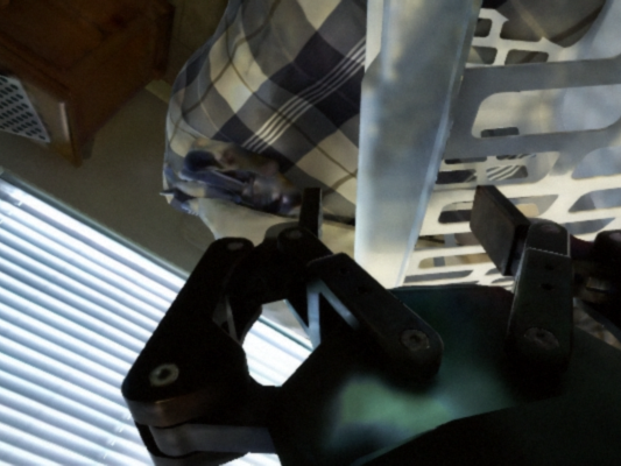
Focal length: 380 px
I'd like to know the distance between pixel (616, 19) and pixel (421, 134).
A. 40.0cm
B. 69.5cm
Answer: A
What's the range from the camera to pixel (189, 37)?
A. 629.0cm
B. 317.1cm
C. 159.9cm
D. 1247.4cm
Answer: C
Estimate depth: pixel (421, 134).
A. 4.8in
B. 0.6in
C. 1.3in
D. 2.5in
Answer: A
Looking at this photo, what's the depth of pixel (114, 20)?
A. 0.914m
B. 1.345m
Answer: B
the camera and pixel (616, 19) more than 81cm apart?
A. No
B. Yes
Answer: A
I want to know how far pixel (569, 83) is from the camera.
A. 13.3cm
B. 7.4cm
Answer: A
